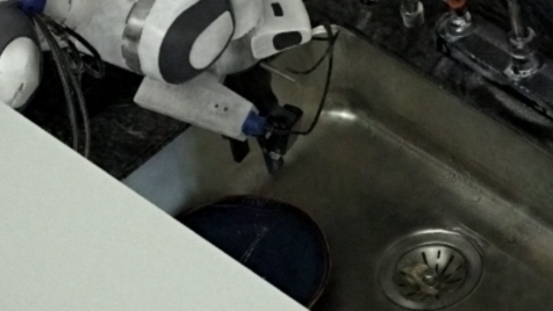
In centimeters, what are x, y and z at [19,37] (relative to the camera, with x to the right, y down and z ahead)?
(-23.5, -10.8, 335.3)

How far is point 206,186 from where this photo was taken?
4160 mm

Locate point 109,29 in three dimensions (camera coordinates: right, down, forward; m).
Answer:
(-0.169, -0.128, 3.722)

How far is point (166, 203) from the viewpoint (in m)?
4.12

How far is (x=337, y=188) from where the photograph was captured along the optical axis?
417.4 cm

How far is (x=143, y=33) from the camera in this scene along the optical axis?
12.150ft

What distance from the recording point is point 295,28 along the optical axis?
3823 mm

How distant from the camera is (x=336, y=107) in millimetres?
4238

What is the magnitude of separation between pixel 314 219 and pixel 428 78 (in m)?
0.20

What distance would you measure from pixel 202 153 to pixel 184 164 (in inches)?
1.09

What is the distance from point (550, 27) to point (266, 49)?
0.38m

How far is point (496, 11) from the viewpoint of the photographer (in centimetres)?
411.7

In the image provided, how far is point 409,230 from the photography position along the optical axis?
4.12 m

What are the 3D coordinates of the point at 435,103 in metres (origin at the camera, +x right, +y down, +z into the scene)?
(0.177, -0.058, 4.097)

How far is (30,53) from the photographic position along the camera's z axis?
3.36m
